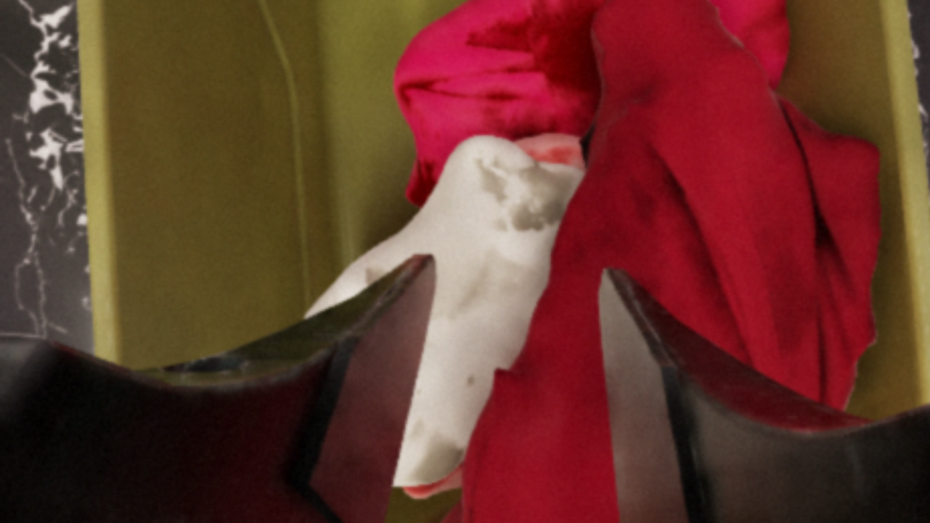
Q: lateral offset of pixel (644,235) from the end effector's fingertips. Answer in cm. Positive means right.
+4.0
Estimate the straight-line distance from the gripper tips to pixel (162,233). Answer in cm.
15.3
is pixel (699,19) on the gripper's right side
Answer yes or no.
Yes.
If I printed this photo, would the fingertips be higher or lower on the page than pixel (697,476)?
Higher.
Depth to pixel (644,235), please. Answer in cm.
19.7
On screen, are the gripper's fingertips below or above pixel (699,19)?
Below.
